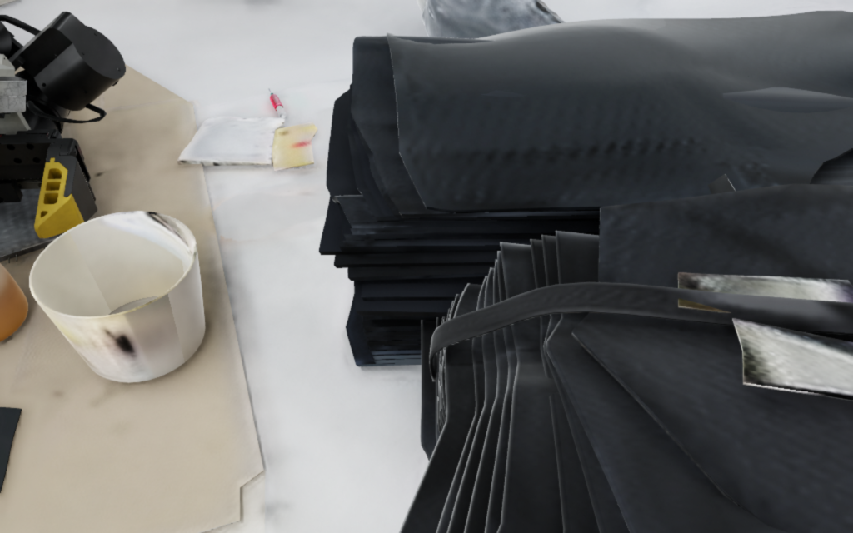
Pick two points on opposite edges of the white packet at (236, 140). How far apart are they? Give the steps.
Actual size ≈ 13.1 cm
Opposite edges: (192, 138), (311, 146)
Size in pixels = √((311 − 192)² + (146 − 138)²) = 119 px
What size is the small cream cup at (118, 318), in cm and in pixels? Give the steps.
Actual size ≈ 12.9 cm
Opposite edges: (107, 215), (126, 382)
Size in pixels = √((126 − 107)² + (382 − 215)²) = 168 px
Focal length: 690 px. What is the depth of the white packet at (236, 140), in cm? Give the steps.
Distance = focal length × actual size ÷ size in pixels = 690 × 13.1 ÷ 119 = 76.0 cm
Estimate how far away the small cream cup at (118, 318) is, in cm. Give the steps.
Distance = focal length × actual size ÷ size in pixels = 690 × 12.9 ÷ 168 = 53.0 cm
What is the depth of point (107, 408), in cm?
50.4
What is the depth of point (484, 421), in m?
0.32
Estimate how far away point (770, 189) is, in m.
0.40
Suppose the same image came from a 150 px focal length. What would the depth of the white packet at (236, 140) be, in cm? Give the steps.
Distance = focal length × actual size ÷ size in pixels = 150 × 13.1 ÷ 119 = 16.5 cm
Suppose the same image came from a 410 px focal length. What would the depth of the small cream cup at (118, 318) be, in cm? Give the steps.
Distance = focal length × actual size ÷ size in pixels = 410 × 12.9 ÷ 168 = 31.5 cm
